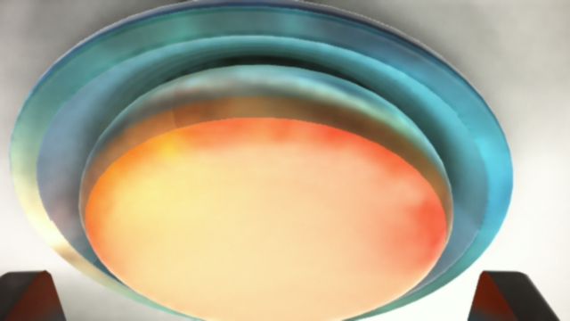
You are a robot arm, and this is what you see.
**what move, relative to the hand itself, reaches the surface at (0, 145)
In mm, please. Use signs: + is left and up and forward.**
[62, 18, 23]

**In the picture from the camera on the wrist, what's the up/down difference between the surface at (537, 28) and the gripper's direction line? In mm, please. Positive means up.**
46

**Am I to the right of the surface at (537, 28), meaning I should slide left? Return a boolean.**
False

**How far is it from the fingertips to the surface at (304, 47)? In mm, please.**
45

